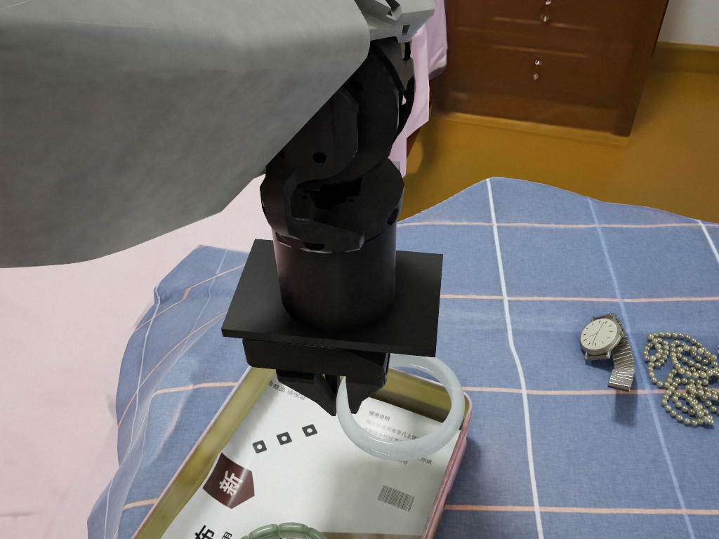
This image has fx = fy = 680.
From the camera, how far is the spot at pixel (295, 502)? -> Approximately 0.437 meters.
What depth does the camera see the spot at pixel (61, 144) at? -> 0.138 meters, roughly.
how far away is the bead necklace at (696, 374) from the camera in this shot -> Close to 0.496 meters.
